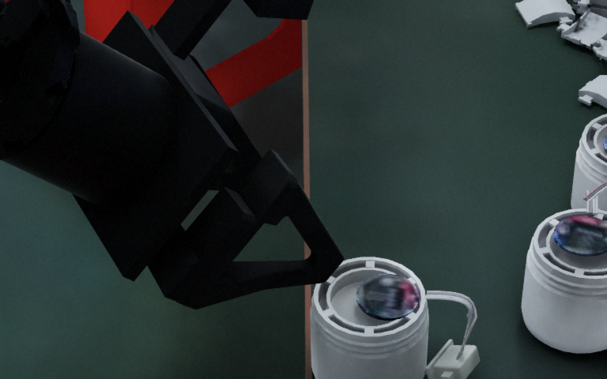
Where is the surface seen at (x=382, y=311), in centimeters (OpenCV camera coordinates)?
(3.5, 5.5, 85.0)

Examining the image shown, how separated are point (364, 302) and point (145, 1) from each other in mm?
1187

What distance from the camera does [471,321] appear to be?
857 millimetres

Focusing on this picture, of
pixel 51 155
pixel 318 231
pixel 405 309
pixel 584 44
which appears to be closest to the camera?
pixel 51 155

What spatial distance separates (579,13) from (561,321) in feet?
0.962

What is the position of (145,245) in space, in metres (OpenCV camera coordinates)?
(-0.060, 0.021, 0.716)

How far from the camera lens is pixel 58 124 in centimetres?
69.2

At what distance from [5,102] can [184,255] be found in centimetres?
9.2

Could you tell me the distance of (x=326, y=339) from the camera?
2.796 feet

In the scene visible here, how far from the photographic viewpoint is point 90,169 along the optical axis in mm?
712

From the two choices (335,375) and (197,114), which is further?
(335,375)

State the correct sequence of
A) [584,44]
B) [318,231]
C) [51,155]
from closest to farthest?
[51,155], [318,231], [584,44]

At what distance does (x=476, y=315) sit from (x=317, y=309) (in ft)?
0.236

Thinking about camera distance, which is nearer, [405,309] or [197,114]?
[197,114]

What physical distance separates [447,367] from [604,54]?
0.285 metres

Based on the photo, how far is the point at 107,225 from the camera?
2.411 ft

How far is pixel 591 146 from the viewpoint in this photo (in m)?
0.962

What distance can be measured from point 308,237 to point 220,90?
1.388m

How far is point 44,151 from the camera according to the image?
27.48 inches

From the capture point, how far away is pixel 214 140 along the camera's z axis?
2.331 ft

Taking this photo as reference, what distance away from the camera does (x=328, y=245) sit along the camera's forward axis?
773mm

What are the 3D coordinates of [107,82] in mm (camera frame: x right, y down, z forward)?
(-73, -40, 704)

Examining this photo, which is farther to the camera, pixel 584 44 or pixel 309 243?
pixel 584 44
